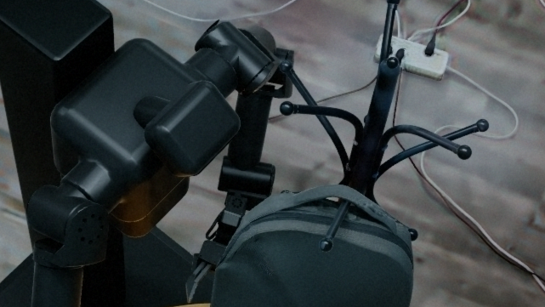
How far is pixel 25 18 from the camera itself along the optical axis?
218.0cm

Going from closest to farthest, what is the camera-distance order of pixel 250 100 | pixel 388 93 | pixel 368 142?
pixel 388 93 → pixel 368 142 → pixel 250 100

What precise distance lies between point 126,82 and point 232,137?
229mm

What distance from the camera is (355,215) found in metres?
2.076

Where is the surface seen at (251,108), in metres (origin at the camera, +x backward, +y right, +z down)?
(-2.673, -0.045, -0.096)

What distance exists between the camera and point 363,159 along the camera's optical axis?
2.076m

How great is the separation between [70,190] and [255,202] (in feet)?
2.067

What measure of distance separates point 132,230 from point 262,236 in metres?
0.426

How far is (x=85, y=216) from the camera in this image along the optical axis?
2093 millimetres

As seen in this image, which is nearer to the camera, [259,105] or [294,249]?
[294,249]

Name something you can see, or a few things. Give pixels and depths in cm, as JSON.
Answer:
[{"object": "white power strip", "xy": [410, 57], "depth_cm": 396.0}, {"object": "black coat rack", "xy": [371, 149], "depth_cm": 204.2}]

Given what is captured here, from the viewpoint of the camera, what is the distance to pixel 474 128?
209.1 centimetres

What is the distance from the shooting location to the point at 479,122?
6.845 ft

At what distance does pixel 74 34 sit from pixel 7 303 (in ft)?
4.187

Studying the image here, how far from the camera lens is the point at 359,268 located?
2089mm

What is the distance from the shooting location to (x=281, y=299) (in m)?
2.186

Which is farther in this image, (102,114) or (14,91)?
(14,91)

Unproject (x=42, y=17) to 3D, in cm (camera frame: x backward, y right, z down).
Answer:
(-218.4, -40.0, -23.7)
